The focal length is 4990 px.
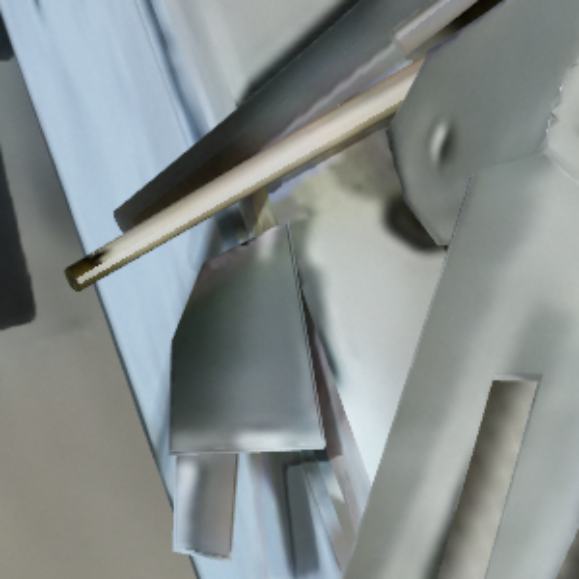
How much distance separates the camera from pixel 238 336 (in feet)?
2.319

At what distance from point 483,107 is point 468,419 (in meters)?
0.059

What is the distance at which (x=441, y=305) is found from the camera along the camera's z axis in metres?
0.658

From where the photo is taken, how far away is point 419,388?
2.138 ft

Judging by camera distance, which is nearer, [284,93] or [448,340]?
[448,340]

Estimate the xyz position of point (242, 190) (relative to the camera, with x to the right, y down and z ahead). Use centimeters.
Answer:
(-0.7, -1.4, 70.6)

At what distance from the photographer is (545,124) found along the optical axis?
0.674 meters

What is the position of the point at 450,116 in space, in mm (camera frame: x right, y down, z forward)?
(23, -24, 700)

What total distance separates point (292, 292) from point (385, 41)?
40mm

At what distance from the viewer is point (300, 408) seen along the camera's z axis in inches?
27.69

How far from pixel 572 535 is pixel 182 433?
0.250 ft

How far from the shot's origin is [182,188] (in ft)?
2.325

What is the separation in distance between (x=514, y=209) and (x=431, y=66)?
45 mm

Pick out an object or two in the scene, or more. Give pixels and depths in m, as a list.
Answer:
- thin beige rod (329,134): 0.712 m

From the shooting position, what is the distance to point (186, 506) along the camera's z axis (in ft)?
2.298

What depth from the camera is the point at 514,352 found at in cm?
65.7

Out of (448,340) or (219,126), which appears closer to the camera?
(448,340)
